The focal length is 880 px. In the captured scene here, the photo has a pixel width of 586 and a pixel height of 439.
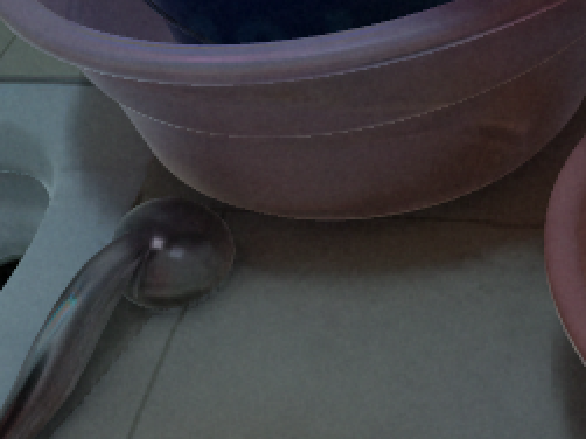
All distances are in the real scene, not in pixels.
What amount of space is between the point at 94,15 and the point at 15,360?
0.935 feet

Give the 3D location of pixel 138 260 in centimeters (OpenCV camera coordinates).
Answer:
(-10.0, 2.7, 57.0)

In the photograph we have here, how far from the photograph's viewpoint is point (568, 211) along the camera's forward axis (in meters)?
0.44

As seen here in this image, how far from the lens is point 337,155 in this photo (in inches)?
21.99

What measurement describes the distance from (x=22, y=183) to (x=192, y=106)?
41.2 centimetres

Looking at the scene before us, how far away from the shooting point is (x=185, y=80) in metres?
0.47

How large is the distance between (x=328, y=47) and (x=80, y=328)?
0.23 metres

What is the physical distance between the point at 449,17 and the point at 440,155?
0.14m

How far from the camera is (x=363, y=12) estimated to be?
0.52 m

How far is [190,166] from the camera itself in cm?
62.9

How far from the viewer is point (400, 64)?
0.48 metres

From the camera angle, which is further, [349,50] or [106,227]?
[106,227]

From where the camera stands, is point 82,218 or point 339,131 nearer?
point 339,131

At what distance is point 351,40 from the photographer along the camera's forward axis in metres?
0.45

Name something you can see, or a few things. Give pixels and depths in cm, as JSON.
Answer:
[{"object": "silver hand shower", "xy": [180, 269], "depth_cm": 58.1}]

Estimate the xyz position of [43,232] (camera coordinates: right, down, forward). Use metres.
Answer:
(-0.195, 0.010, 0.683)

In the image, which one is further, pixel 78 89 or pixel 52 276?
pixel 78 89

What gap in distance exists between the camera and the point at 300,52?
0.45 metres
